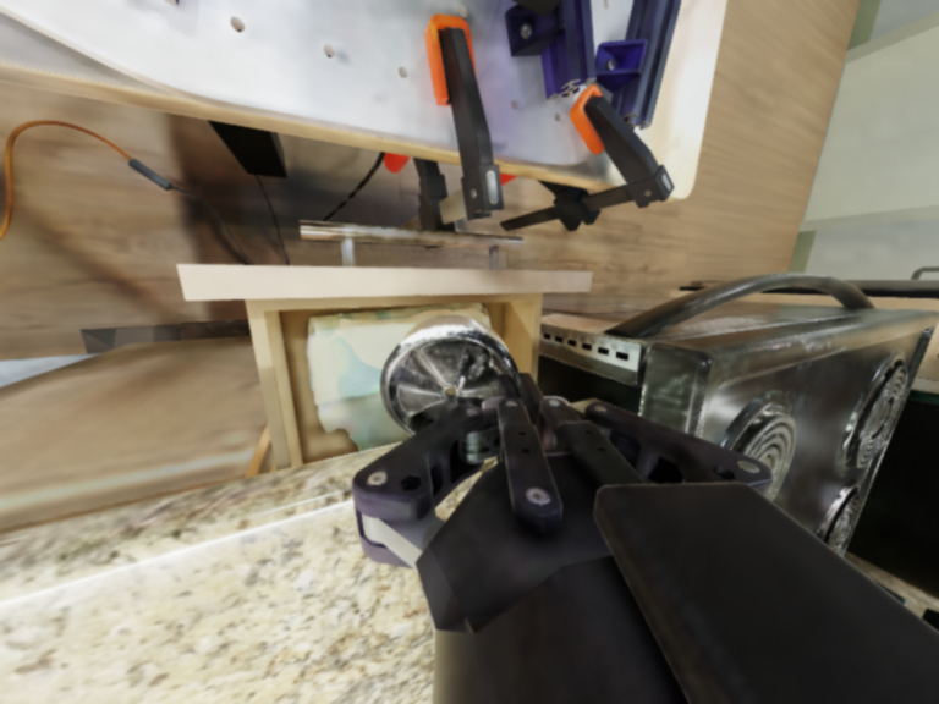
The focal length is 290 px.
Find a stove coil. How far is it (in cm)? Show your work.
Pixel: (866, 445)
Edges: (854, 464), (903, 365)
Apparent size = √((903 - 854)² + (464 - 365)²) = 110 px
Actual size ≈ 17.8 cm
Distance from the camera = focal length × actual size / apparent size = 290 × 17.8 / 110 = 46.9 cm
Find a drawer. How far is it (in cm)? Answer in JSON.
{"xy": [286, 317], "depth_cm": 25.2}
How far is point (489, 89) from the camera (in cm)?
19.7
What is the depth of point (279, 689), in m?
0.180
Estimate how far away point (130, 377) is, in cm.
43.9
